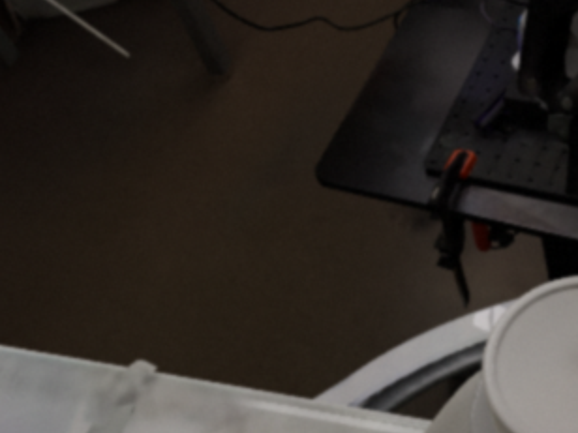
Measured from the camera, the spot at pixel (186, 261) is 2.17 meters away.
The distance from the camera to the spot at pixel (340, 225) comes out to 2.09 meters.
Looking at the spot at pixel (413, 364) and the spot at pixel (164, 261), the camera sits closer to the spot at pixel (413, 364).
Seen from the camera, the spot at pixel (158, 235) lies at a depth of 2.25 meters.
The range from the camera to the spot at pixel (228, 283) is 2.09 meters.
